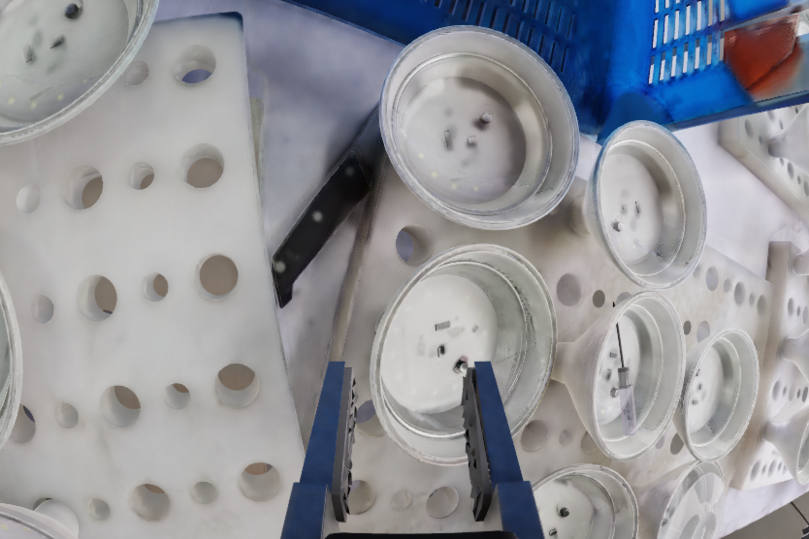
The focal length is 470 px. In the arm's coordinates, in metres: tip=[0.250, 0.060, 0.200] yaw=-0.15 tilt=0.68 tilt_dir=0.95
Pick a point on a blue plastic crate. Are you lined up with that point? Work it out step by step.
Blue plastic crate: at (766, 38)
Where the gripper would land if lowered straight down: (301, 311)
Error right in the picture ≈ 0.281 m
Error up in the picture ≈ 0.198 m
Picture right, in the arm's axes = (cos(yaw), sin(yaw)) = (cos(-0.15), sin(-0.15)) = (0.989, -0.149)
Picture up, in the arm's axes = (-sin(yaw), cos(yaw)) = (0.149, 0.989)
Move = error right × picture right + error up × picture up = 0.281 × (0.989, -0.149) + 0.198 × (0.149, 0.989) = (0.307, 0.154) m
Goal = tip + move = (0.250, 0.060) + (0.307, 0.154) = (0.557, 0.214) m
Distance to move = √(0.307² + 0.154²) = 0.343 m
Lined up (within 0.02 m)? 0.343 ≥ 0.02, so no
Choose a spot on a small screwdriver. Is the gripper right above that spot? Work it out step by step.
Small screwdriver: at (629, 420)
Where the gripper would land if lowered straight down: (301, 311)
Error right in the picture ≈ 0.207 m
Error up in the picture ≈ -0.077 m
Picture right, in the arm's axes = (cos(yaw), sin(yaw)) = (cos(-0.15), sin(-0.15)) = (0.989, -0.149)
Picture up, in the arm's axes = (-sin(yaw), cos(yaw)) = (0.149, 0.989)
Move = error right × picture right + error up × picture up = 0.207 × (0.989, -0.149) + (-0.077) × (0.149, 0.989) = (0.193, -0.107) m
Goal = tip + move = (0.250, 0.060) + (0.193, -0.107) = (0.443, -0.047) m
Distance to move = √(0.193² + (-0.107)²) = 0.221 m
Lined up (within 0.02 m)? 0.221 ≥ 0.02, so no
